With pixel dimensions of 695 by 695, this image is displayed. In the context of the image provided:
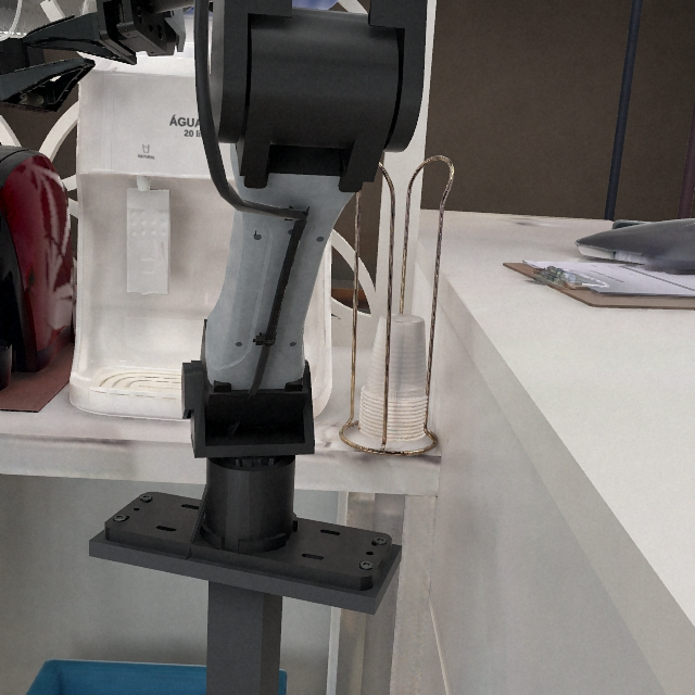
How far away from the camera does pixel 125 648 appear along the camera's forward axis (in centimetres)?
138.5

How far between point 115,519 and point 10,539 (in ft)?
2.662

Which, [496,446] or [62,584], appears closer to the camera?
[496,446]

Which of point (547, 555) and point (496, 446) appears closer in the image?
point (547, 555)

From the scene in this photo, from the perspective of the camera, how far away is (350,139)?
406 mm

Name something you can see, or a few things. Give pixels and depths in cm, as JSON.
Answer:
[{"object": "gold wire cup holder", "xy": [345, 440], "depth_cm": 87.2}, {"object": "white water dispenser", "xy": [119, 379], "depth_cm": 93.7}, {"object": "brown clipboard", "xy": [598, 283], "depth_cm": 87.2}]

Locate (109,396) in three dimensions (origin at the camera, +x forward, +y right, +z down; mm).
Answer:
(905, -248, 51)

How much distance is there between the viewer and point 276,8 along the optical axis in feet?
1.218

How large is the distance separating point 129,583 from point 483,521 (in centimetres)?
89.1

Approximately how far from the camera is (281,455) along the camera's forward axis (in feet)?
1.987

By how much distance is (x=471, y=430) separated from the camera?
690 mm

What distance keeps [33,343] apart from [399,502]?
0.478 meters

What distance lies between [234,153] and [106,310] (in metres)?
0.588

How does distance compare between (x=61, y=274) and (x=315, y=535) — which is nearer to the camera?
(x=315, y=535)

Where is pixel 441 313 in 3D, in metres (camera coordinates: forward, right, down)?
(0.919, 0.099, -0.036)

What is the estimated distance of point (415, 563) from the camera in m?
0.886

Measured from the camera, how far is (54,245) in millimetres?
1044

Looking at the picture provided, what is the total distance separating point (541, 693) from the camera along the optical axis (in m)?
0.441
